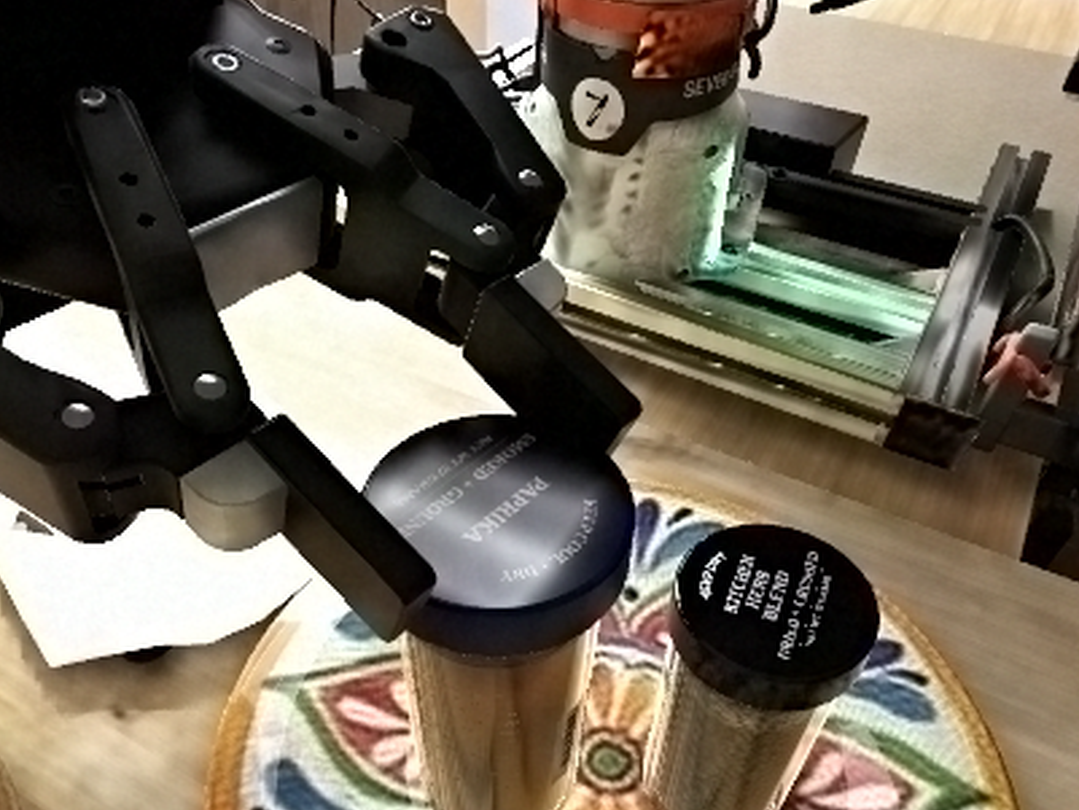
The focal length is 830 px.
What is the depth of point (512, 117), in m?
0.175
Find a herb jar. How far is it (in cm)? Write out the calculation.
Position in the image: (695, 733)
Opposite edges: (651, 730), (793, 781)
Span in pixels = √((793 − 651)² + (781 − 730)²) = 151 px
Real span ≈ 4.3 cm
Distance = focal length × real span / span in pixels = 830 × 4.3 / 151 = 23.6 cm
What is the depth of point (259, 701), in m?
0.294
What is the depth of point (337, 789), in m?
0.278
